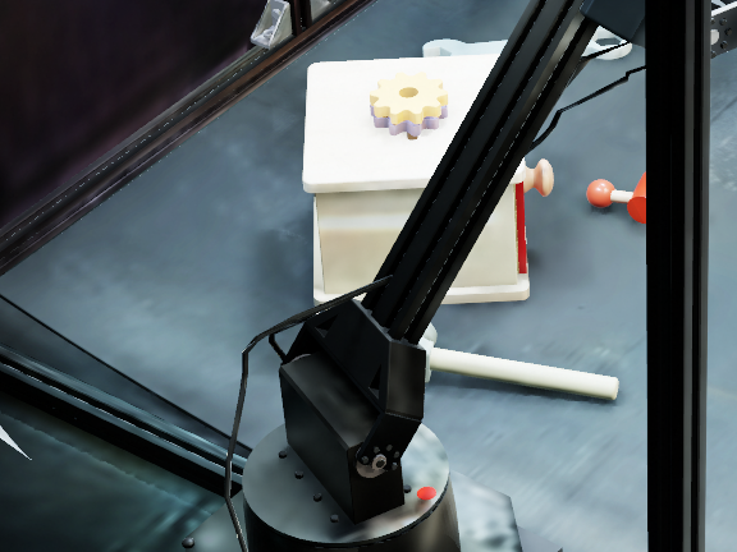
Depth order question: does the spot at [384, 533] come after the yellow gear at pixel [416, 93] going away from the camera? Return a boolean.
False
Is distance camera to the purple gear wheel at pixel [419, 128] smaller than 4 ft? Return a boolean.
False
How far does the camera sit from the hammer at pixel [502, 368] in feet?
6.3
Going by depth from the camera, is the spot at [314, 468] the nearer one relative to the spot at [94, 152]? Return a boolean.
True
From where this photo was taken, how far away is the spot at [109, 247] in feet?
6.9
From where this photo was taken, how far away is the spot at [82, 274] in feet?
6.8
